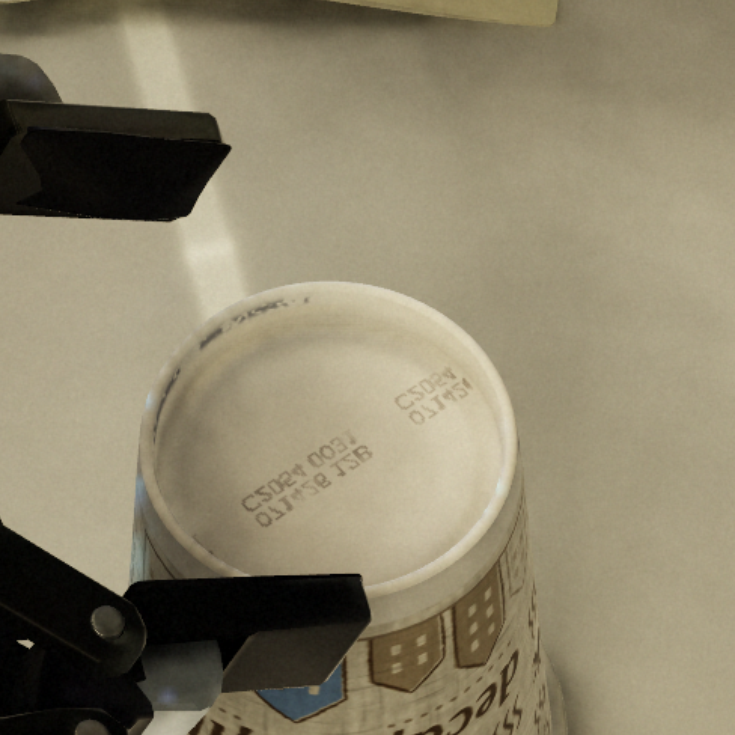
Please report the distance between the lens and the spot at pixel (77, 437). [centimeters] Round it. Leave out the unit. -> 63
What's the range from the camera to the spot at pixel (112, 356) in centimeters? Round it. Leave out the unit. -> 64
What's the distance to the spot at pixel (79, 680) from the camera position in centimeters? Round it. Leave out the unit. -> 42
the depth at the spot at pixel (217, 339) in centimeters? Round it. Leave out the unit. -> 51
camera to the spot at pixel (657, 713) distance pls
[centimeters] Round it. Leave out the unit. -> 59
How big is the depth gap between the spot at pixel (192, 51) and the spot at pixel (12, 693) in centimeters? Round it. Leave out the unit. -> 24
